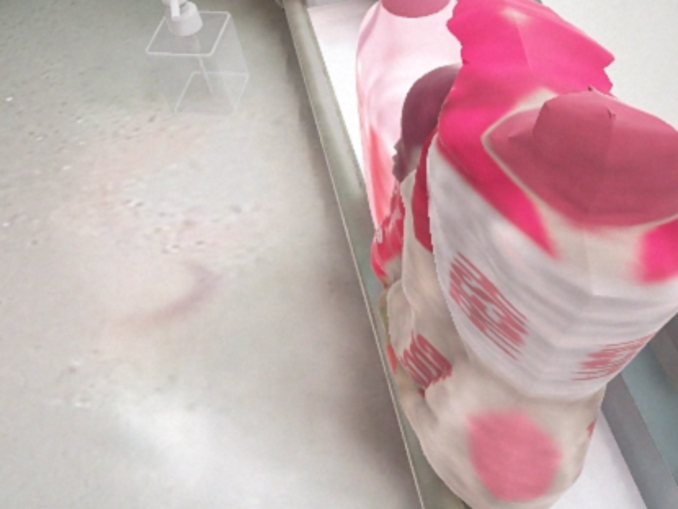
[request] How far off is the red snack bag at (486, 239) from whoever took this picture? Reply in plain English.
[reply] It's roughly 22.7 centimetres from the lens.
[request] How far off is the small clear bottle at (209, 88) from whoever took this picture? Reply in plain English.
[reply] It's roughly 65.2 centimetres from the lens.
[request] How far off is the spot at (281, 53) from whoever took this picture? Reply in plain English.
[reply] It's roughly 72.8 centimetres from the lens.
